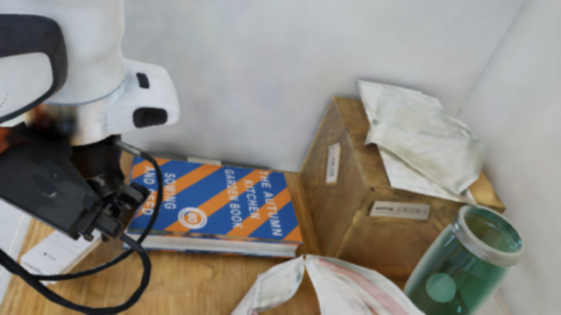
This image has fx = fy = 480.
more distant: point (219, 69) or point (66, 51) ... point (219, 69)
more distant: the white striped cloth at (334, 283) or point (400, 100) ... point (400, 100)
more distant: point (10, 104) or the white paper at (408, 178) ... white paper at (408, 178)
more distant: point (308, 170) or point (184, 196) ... point (308, 170)
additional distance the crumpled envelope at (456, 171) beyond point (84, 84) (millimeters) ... 271
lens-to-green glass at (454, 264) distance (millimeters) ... 576
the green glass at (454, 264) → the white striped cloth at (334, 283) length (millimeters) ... 149
